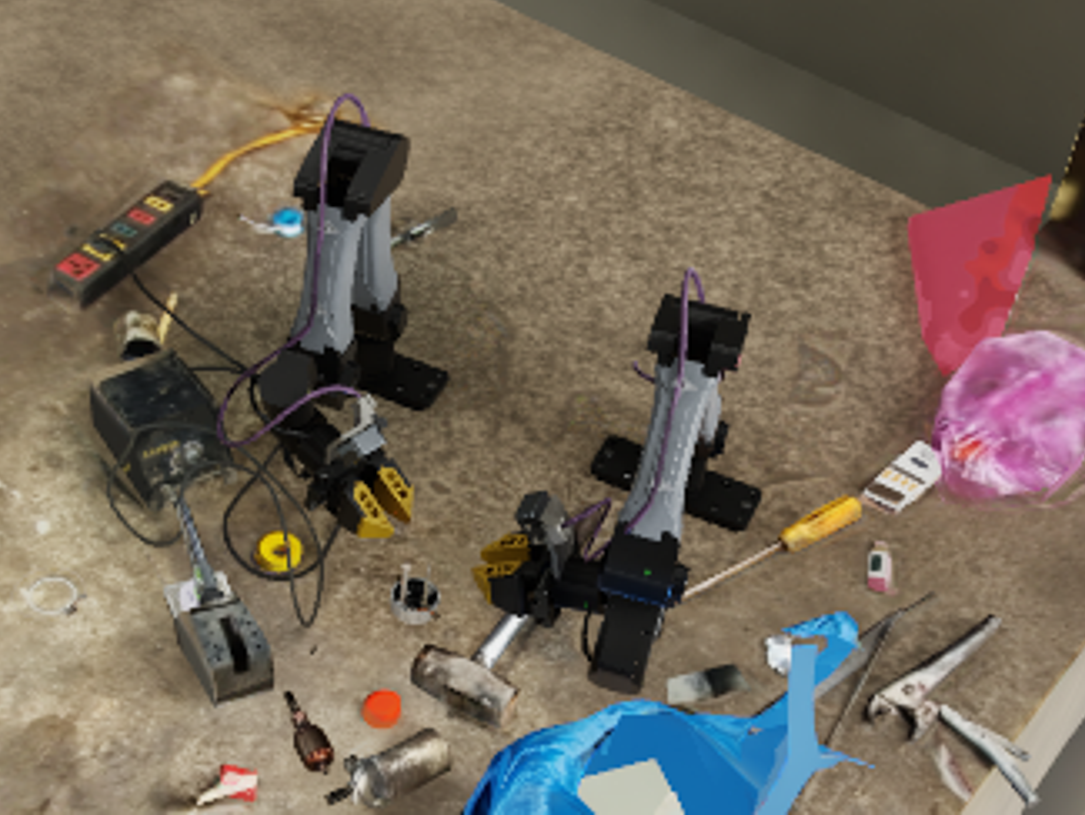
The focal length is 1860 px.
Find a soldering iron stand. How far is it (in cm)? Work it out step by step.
Position in the image: (225, 659)
Endpoints: (200, 598), (250, 697)
Apparent span = sqrt((250 - 200)^2 + (697 - 598)^2) = 111 px
Physical span ≈ 11.7 cm
Distance from the camera = focal length * physical span / apparent span = 1860 * 11.7 / 111 = 196.1 cm
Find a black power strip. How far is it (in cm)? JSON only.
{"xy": [101, 268], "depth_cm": 243.7}
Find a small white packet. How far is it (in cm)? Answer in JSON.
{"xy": [919, 459], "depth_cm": 226.4}
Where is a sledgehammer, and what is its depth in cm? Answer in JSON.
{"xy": [432, 673], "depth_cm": 195.7}
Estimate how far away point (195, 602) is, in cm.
202.6
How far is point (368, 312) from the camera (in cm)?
223.1
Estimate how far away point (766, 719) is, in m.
1.722
